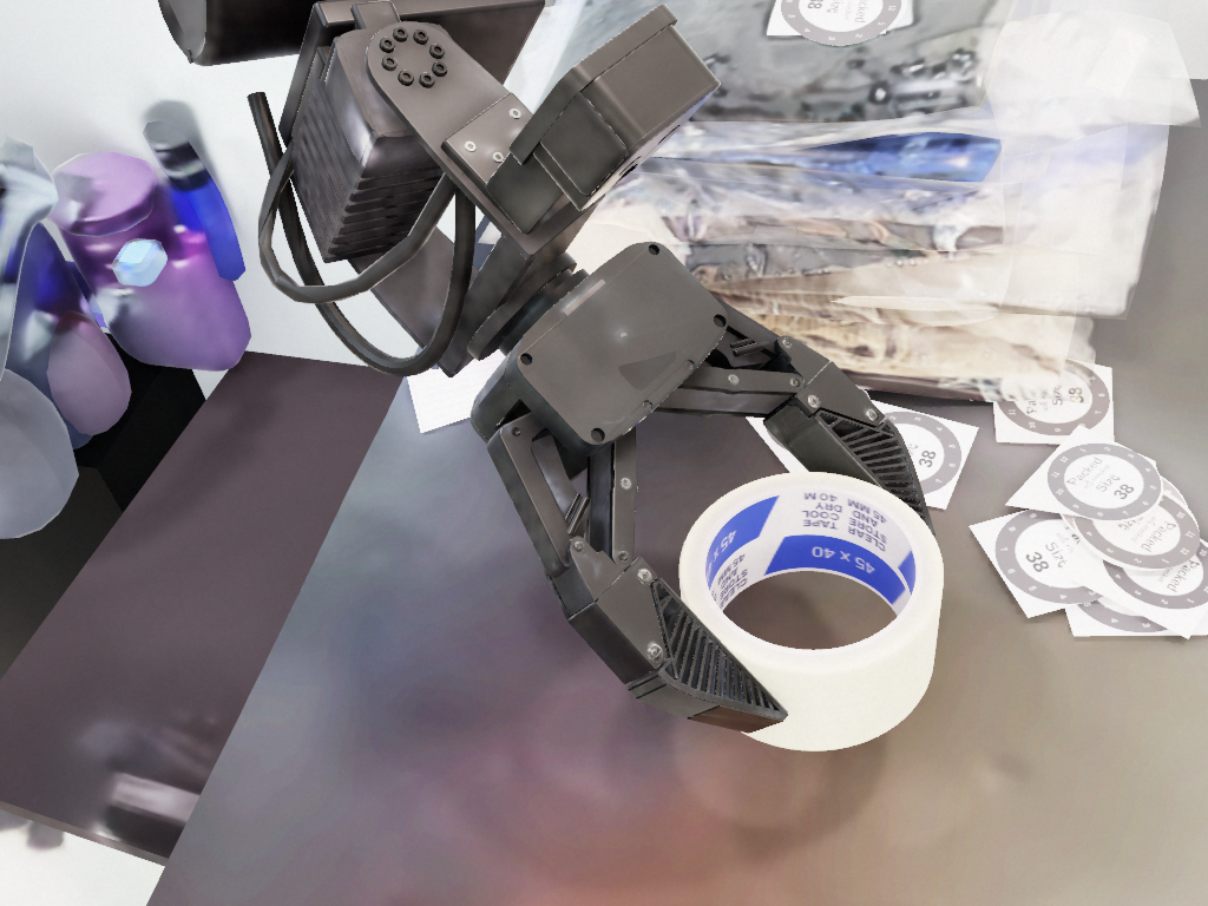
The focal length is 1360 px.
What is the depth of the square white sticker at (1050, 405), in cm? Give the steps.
Physical size ≈ 5.4 cm
Edges: (993, 408), (1112, 402)
Size in pixels = √((1112 - 993)² + (408 - 402)²) = 119 px
Distance = focal length × physical size / size in pixels = 1360 × 5.4 / 119 = 61.7 cm
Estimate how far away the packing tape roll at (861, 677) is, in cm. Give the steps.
Physical size ≈ 10.0 cm
Edges: (766, 477), (883, 732)
Size in pixels = √((883 - 766)² + (732 - 477)²) = 281 px
Distance = focal length × physical size / size in pixels = 1360 × 10.0 / 281 = 48.4 cm
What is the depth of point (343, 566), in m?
0.62
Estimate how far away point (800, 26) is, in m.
0.63
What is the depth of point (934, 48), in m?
0.60
